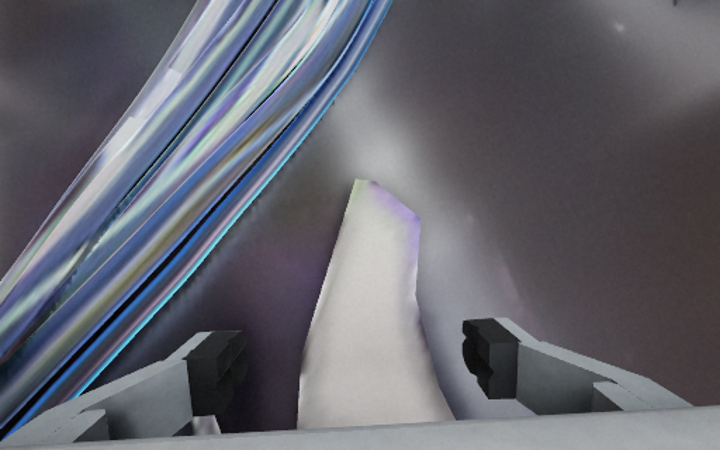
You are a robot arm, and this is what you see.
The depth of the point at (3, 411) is 10.4 centimeters.
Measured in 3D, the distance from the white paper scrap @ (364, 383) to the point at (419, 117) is 15.6 centimeters.
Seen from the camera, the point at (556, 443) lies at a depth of 3.2 centimeters.
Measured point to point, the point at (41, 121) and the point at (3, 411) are 16.4 centimeters apart.
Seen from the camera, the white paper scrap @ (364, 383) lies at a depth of 11.1 centimeters.
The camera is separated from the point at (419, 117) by 15.7 centimeters.
